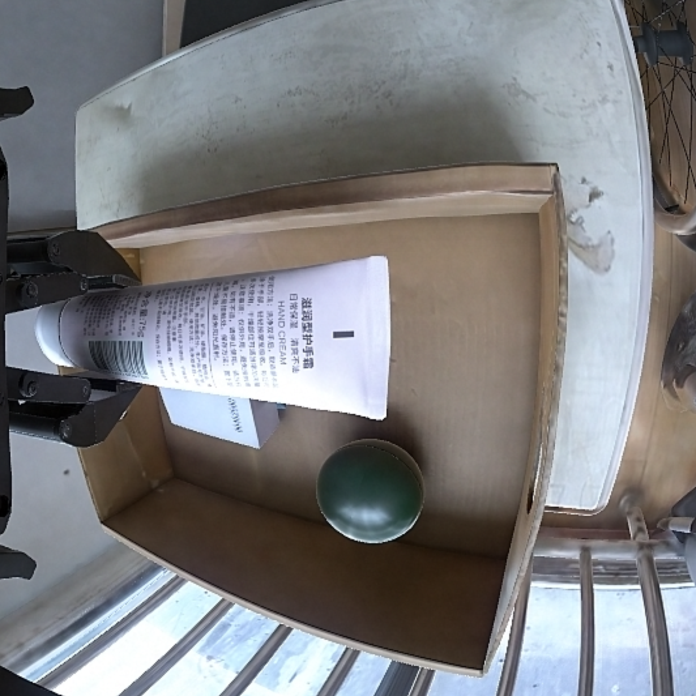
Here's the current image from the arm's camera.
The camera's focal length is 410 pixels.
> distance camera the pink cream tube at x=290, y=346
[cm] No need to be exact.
Estimated at 12 cm.
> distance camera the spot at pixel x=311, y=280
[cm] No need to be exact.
Estimated at 12 cm.
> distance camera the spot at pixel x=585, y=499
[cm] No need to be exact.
Estimated at 25 cm.
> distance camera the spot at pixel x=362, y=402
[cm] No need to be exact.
Estimated at 13 cm.
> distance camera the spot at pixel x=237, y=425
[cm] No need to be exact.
Estimated at 29 cm.
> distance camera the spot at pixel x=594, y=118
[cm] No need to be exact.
Estimated at 19 cm.
